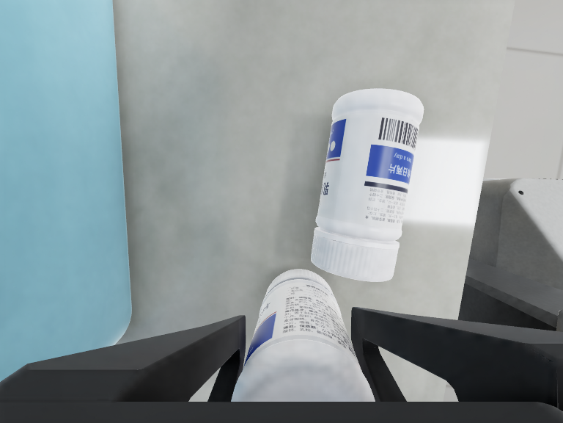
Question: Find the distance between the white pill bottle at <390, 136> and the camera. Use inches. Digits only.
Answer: 4.4

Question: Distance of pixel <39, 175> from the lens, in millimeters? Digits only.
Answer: 97

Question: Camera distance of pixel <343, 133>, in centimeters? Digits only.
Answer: 12.0

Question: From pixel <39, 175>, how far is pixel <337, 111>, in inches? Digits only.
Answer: 5.1

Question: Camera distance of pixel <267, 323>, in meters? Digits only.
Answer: 0.098

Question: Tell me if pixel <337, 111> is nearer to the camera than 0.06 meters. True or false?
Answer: false

